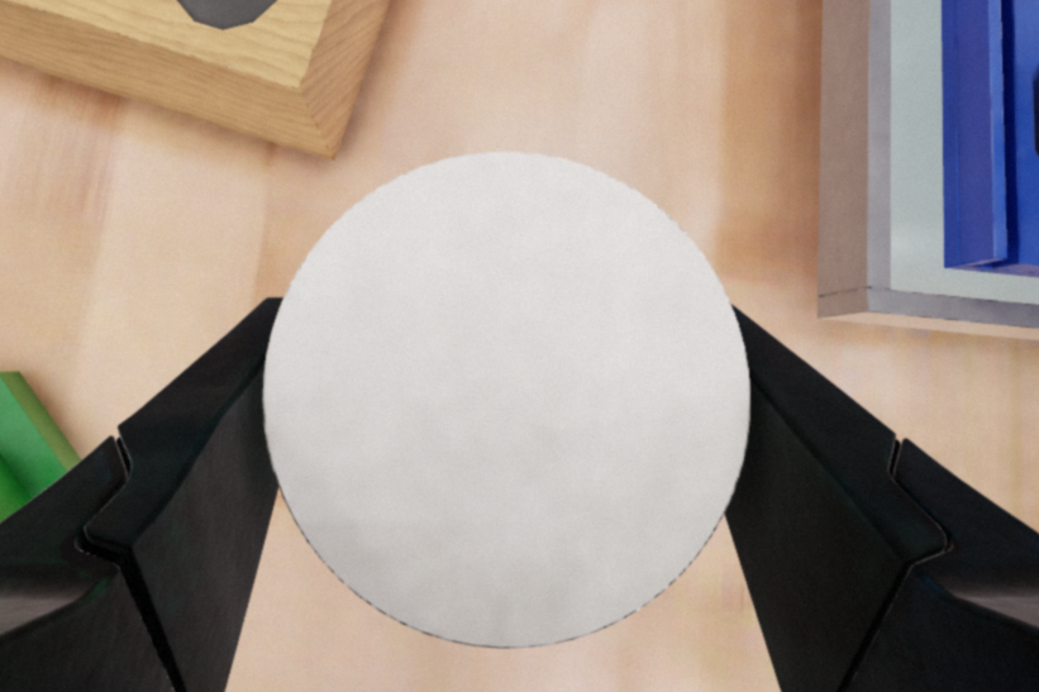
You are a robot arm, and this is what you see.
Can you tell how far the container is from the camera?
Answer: 9.0cm
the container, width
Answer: 5.8cm
